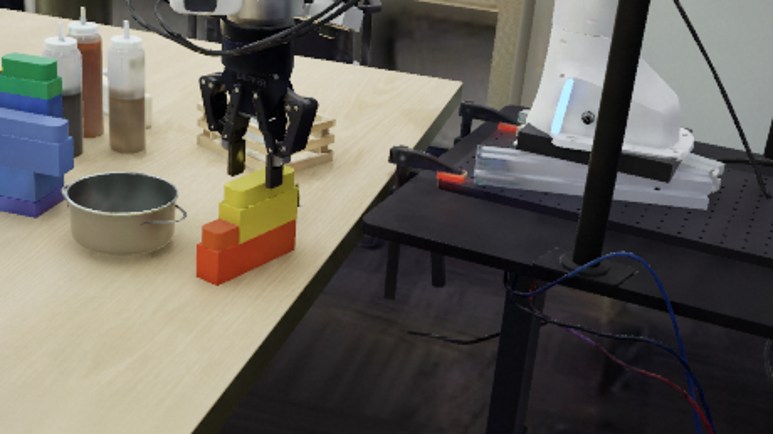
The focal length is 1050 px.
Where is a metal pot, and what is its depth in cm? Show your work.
Location: (141, 221)
Edge pixels: (70, 225), (176, 200)
Size in pixels = sqrt((176 - 70)^2 + (225 - 200)^2) = 109 px
Physical size: about 11.4 cm
Depth = focal length * physical size / size in pixels = 1050 * 11.4 / 109 = 109.8 cm
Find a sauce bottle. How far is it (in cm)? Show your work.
Location: (133, 120)
Edge pixels: (126, 50), (126, 154)
Size in pixels = 154 - 50 = 104 px
Physical size: about 14.0 cm
Depth = focal length * physical size / size in pixels = 1050 * 14.0 / 104 = 141.3 cm
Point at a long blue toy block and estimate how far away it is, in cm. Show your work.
Location: (10, 143)
Edge pixels: (12, 168), (22, 111)
Size in pixels = sqrt((22 - 12)^2 + (168 - 111)^2) = 58 px
Physical size: about 6.5 cm
Depth = focal length * physical size / size in pixels = 1050 * 6.5 / 58 = 117.7 cm
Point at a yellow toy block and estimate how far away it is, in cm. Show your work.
Location: (259, 212)
Edge pixels: (248, 175), (271, 230)
Size in pixels = sqrt((271 - 248)^2 + (230 - 175)^2) = 60 px
Physical size: about 6.6 cm
Depth = focal length * physical size / size in pixels = 1050 * 6.6 / 60 = 115.5 cm
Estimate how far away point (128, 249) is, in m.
1.113
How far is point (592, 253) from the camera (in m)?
1.174
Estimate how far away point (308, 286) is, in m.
1.112
